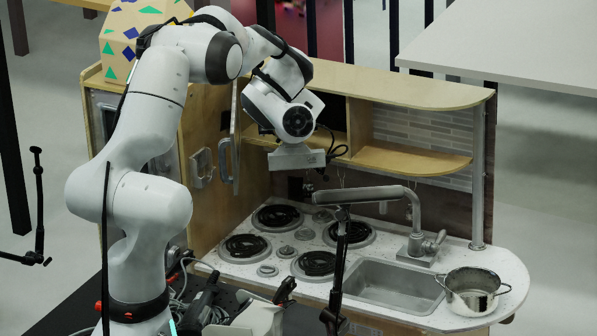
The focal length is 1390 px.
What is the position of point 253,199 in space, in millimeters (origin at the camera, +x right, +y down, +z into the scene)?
(-115, 82, 3581)

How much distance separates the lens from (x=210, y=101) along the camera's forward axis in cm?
328.9

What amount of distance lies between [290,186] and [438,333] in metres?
0.65

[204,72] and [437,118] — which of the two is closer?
[204,72]

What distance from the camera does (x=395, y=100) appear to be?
3.17 m

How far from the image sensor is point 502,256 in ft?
10.98

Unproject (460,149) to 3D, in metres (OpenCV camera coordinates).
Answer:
(0.384, -0.044, 3.290)

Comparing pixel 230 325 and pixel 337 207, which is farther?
pixel 337 207

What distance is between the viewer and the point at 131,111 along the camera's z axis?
101.16 inches

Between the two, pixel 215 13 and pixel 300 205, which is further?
pixel 300 205

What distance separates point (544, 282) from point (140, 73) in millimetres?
2061

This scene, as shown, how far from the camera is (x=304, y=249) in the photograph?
341.4 centimetres

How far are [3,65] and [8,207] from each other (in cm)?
64.8

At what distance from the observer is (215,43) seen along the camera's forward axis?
2.65m

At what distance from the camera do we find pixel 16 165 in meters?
4.55

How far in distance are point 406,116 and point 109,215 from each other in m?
1.00

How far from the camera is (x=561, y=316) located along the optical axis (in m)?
4.11
